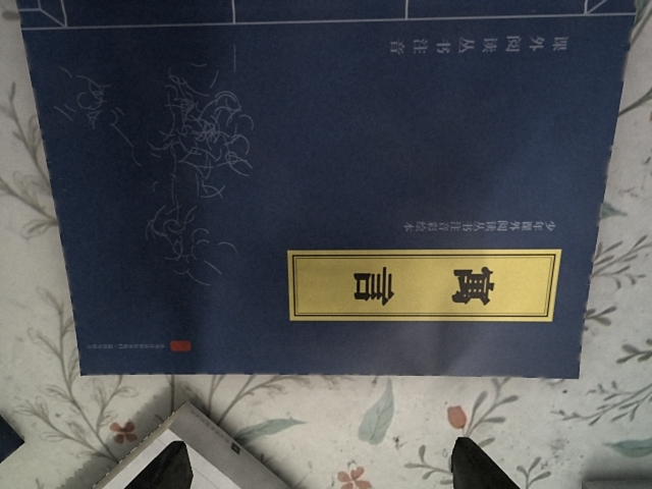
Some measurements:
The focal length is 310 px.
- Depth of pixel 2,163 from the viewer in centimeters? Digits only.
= 11.1
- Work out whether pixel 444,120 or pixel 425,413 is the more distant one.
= pixel 425,413
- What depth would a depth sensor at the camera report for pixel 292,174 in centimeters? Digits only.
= 9.9
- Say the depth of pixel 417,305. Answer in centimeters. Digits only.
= 10.6
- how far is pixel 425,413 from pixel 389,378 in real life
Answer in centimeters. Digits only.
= 2.2
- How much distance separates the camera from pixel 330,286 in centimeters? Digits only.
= 10.6
